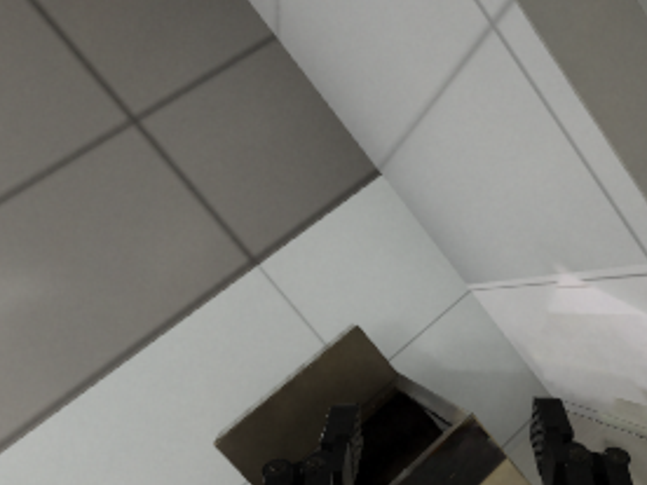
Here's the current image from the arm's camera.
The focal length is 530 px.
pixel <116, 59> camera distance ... 42.6 inches
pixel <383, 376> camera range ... 34.6 inches
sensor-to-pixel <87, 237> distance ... 41.0 inches
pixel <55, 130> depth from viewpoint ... 41.7 inches
